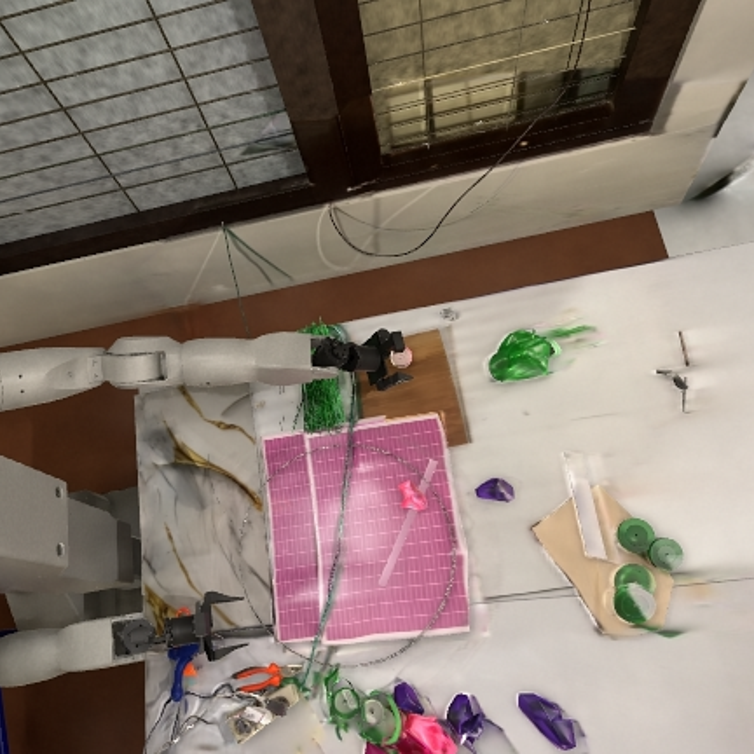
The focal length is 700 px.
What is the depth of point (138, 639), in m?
1.39
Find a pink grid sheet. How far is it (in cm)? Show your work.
Pixel: (360, 611)
Opposite edges: (379, 422), (398, 638)
Size in pixels = sqrt((398 - 379)^2 + (638 - 422)^2) = 217 px
Real size: about 48.5 cm
Depth = focal length * real size / size in pixels = 700 * 48.5 / 217 = 156.5 cm
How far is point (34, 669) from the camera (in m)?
1.41
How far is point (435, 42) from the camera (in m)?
1.74
